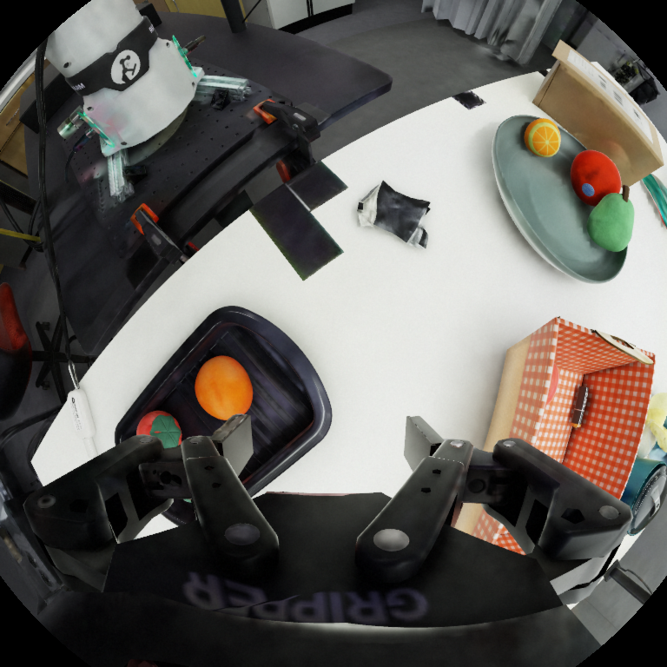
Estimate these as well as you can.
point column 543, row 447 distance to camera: 246 mm
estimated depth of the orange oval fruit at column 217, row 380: 228 mm
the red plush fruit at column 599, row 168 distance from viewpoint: 203 mm
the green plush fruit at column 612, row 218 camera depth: 212 mm
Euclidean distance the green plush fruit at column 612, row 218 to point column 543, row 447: 300 mm
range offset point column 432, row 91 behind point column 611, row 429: 916 mm
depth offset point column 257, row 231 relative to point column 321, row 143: -815 mm
